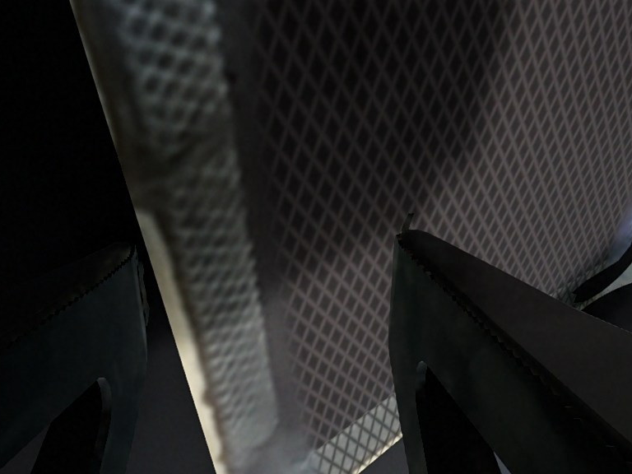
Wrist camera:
> The spot at pixel (384, 7), left of the hand or right of it?
right
> Estimate the distance from the camera to the spot at pixel (224, 38). In inches, please.
roughly 3 in
